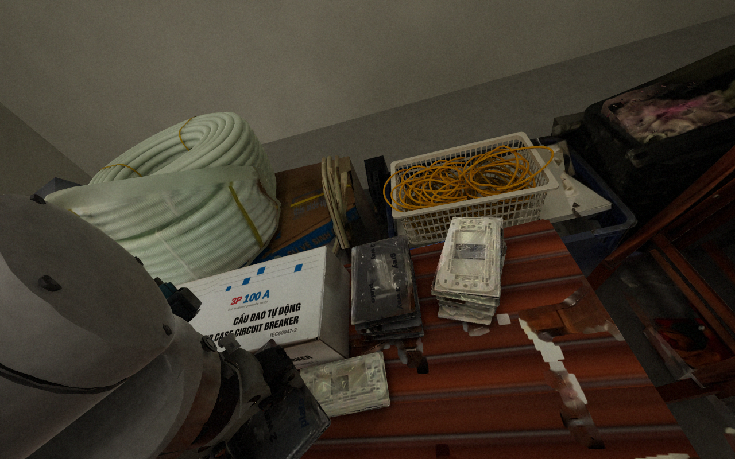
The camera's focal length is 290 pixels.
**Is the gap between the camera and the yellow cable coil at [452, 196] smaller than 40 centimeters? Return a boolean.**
False

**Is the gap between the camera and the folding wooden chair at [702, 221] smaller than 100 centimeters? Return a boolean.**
True

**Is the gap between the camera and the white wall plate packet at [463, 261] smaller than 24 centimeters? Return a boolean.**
False

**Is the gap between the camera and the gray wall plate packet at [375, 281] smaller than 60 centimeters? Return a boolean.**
True

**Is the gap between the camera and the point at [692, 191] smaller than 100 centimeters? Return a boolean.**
True

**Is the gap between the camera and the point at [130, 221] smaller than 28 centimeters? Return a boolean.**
False

